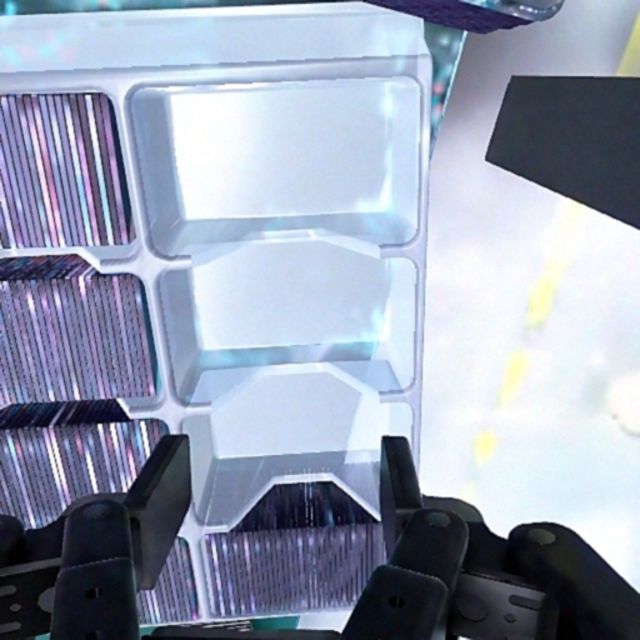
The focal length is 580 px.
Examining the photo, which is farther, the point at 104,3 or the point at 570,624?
the point at 104,3

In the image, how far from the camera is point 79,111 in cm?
18.0

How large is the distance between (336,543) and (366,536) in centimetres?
1.3

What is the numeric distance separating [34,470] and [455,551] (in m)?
0.187

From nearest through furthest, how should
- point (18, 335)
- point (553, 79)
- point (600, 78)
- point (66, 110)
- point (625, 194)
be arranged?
point (66, 110) → point (18, 335) → point (625, 194) → point (600, 78) → point (553, 79)

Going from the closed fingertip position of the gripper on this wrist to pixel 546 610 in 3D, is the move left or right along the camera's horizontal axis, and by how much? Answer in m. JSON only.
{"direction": "right", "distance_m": 0.050}

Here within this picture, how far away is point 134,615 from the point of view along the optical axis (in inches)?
3.28

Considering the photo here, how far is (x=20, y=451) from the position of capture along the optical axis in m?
0.225

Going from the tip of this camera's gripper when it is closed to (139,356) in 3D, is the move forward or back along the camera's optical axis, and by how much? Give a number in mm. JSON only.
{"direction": "forward", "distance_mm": 48}

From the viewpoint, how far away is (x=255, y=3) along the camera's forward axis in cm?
21.0

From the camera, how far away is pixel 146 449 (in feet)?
0.748

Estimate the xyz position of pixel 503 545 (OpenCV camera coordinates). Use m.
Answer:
(0.036, 0.044, 0.113)

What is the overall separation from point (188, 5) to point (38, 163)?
0.264ft

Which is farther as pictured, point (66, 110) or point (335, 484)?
point (335, 484)

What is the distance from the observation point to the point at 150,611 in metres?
0.261

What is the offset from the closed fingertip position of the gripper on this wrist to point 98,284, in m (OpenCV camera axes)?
(-0.068, -0.053, 0.037)

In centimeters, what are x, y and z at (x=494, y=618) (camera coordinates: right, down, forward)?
(3.2, 5.5, 10.6)

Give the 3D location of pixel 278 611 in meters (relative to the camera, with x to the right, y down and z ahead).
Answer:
(-0.019, 0.135, 0.265)

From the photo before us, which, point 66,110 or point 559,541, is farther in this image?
point 66,110

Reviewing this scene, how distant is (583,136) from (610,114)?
0.047 meters

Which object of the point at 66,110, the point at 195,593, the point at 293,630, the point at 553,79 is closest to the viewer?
the point at 293,630

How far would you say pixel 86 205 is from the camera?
19.1cm

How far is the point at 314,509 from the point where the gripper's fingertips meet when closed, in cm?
10.5

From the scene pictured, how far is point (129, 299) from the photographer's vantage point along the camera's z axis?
20.4 cm

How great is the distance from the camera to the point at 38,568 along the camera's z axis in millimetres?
108

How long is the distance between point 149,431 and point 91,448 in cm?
2.4

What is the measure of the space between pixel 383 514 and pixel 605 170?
558 millimetres
